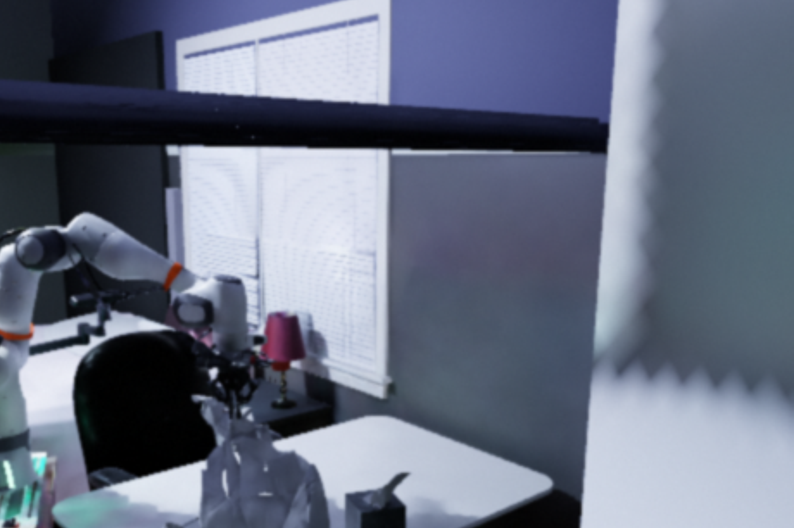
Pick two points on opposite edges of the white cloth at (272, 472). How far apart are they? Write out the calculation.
True size ≈ 27.2 cm
Opposite edges: (202, 477), (317, 470)
Size in the image = √((317 - 202)² + (477 - 470)²) = 115 px
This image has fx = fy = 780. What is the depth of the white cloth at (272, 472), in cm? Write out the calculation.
Distance = focal length × true size / size in the image = 780 × 27.2 / 115 = 184.5 cm
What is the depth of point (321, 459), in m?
2.364
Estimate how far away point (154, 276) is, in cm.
196.7
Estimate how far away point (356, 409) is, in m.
3.000
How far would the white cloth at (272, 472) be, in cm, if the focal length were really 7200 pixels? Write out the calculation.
Distance = focal length × true size / size in the image = 7200 × 27.2 / 115 = 1703.0 cm
